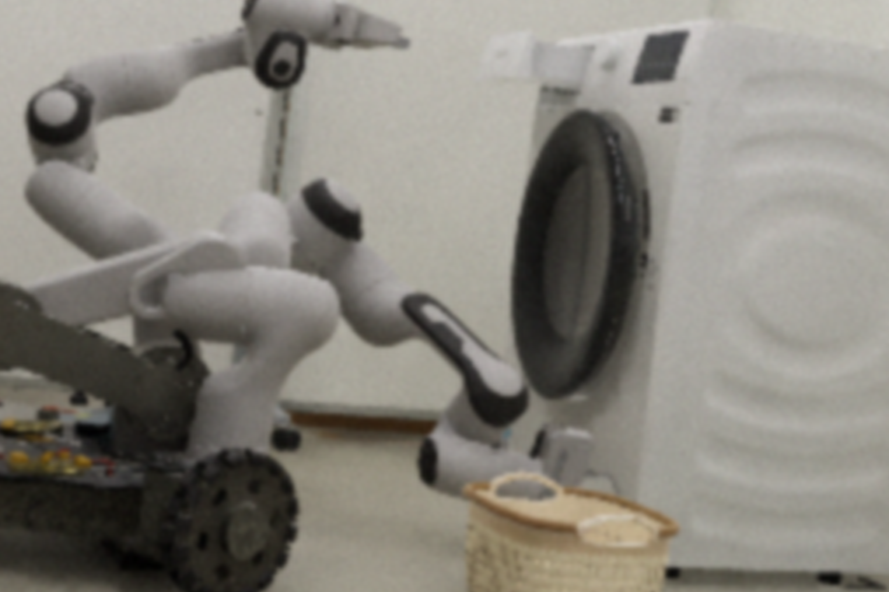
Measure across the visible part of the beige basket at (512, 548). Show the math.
Actual span ≈ 27.3 cm
Edge pixels: (465, 537), (660, 590)
Apparent span = √((660 − 465)² + (590 − 537)²) = 202 px
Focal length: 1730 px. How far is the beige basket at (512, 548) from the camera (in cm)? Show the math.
Depth = focal length × actual span / apparent span = 1730 × 27.3 / 202 = 233.8 cm
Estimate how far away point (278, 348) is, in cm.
235.0
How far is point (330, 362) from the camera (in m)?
3.69
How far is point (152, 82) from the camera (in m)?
2.95
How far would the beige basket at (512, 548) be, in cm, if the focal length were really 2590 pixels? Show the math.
Depth = focal length × actual span / apparent span = 2590 × 27.3 / 202 = 350.0 cm
